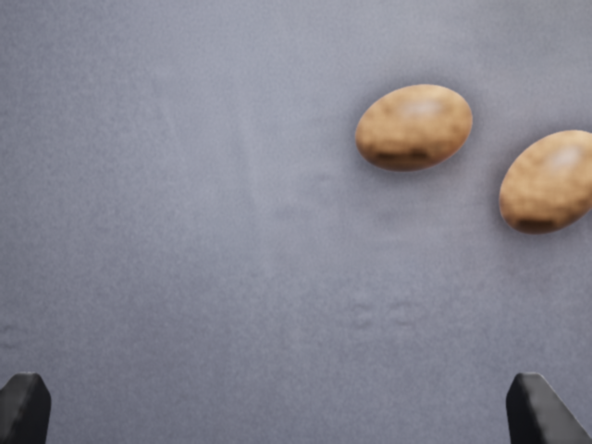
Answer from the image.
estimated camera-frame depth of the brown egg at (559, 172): 12.0 in.
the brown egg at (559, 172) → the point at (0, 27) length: 12.7 in.
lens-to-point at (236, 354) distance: 14.6 in.
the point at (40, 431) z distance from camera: 4.6 in.
